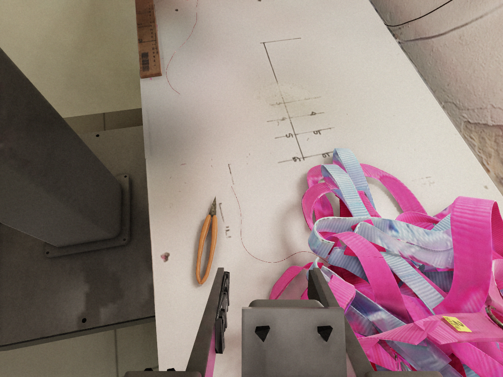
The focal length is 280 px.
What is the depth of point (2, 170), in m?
0.368
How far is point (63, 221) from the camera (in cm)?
53.1
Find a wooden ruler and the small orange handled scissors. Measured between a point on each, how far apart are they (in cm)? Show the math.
Wooden ruler: at (153, 70), depth ~ 44.7 cm
Small orange handled scissors: at (214, 225), depth ~ 32.8 cm
Difference across the image ~ 25.7 cm
Depth difference = 44.7 - 32.8 = 11.9 cm
Distance = sqrt(difference across the image**2 + depth difference**2) = sqrt(25.7**2 + 11.9**2) = 28.3 cm
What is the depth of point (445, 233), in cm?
24.8
